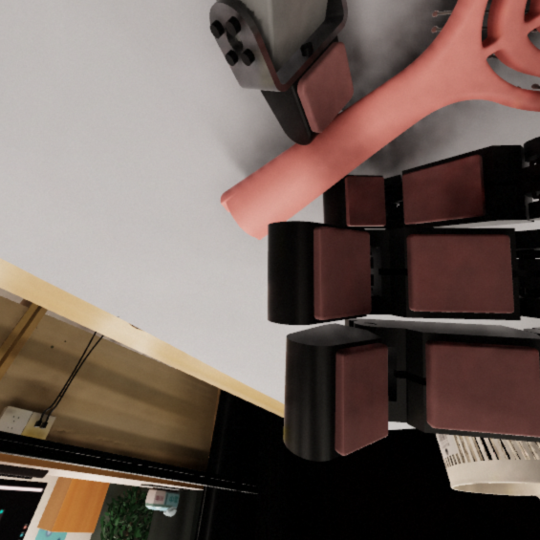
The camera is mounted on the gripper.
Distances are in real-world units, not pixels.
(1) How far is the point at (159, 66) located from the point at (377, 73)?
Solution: 0.097 m
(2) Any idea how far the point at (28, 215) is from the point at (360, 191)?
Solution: 0.222 m
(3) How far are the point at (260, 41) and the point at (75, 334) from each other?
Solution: 1.545 m
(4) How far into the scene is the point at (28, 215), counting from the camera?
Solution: 0.179 m
